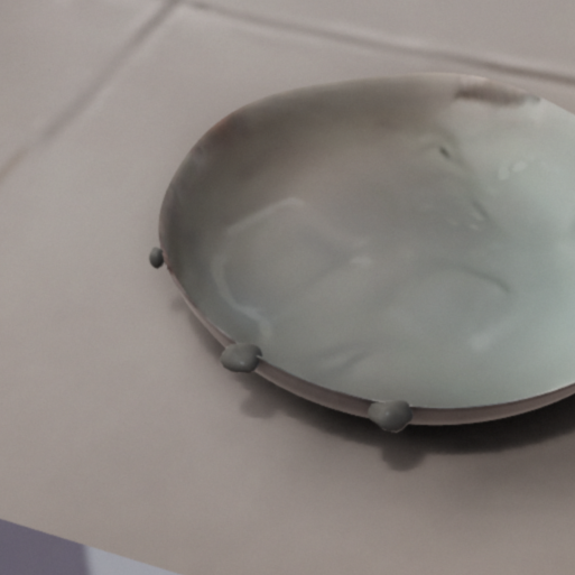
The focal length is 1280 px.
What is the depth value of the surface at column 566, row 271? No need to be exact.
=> ~37 cm
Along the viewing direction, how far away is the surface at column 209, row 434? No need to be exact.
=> ~34 cm
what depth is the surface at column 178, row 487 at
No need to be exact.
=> ~33 cm
